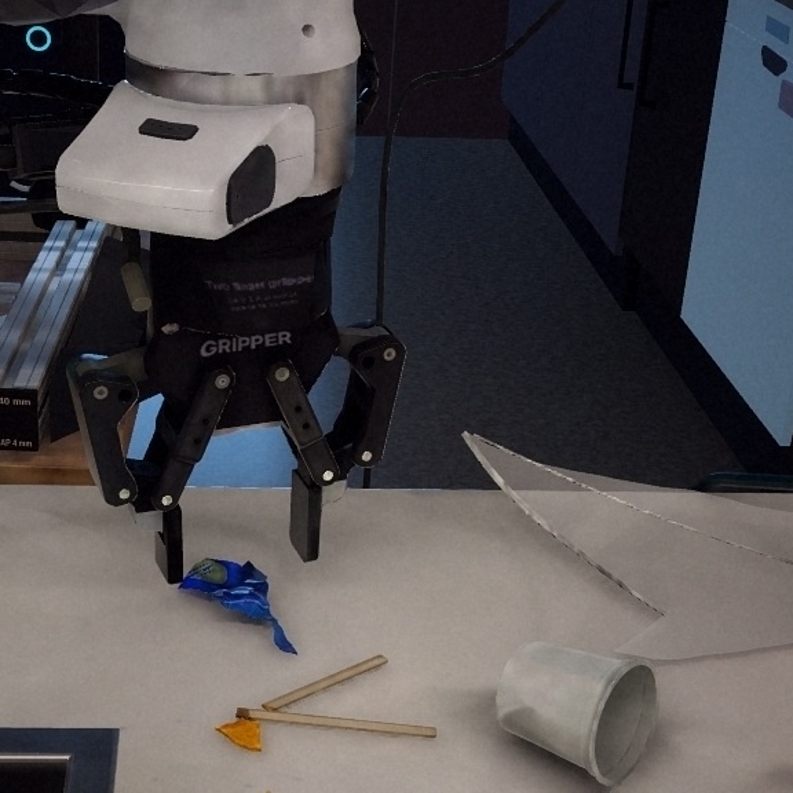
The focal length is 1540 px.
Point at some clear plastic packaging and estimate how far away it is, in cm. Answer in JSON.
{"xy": [745, 552], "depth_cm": 71.6}
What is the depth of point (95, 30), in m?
1.154
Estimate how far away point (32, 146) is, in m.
0.629
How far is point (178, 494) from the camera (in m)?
0.633
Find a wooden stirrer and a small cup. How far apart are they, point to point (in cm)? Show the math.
Wooden stirrer: at (402, 731), depth ≈ 59.7 cm
Small cup: at (605, 730), depth ≈ 59.5 cm
Difference across the image ≈ 7.8 cm
Depth difference = 59.7 − 59.5 = 0.2 cm
Total distance = √(difference across the image² + depth difference²) = √(7.8² + 0.2²) = 7.8 cm
